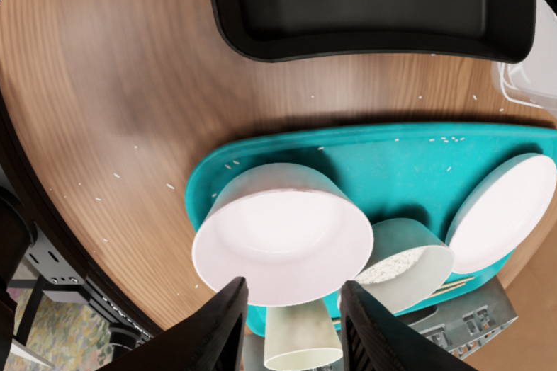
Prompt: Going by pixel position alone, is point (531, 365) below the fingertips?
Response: yep

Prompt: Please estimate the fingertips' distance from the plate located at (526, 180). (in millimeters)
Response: 302

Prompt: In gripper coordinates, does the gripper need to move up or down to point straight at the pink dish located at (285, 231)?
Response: down

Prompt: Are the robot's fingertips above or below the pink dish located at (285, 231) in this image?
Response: below

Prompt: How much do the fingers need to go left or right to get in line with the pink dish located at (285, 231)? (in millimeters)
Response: left by 7

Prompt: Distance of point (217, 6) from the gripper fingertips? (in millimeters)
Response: 118

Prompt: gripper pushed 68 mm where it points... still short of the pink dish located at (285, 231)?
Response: yep

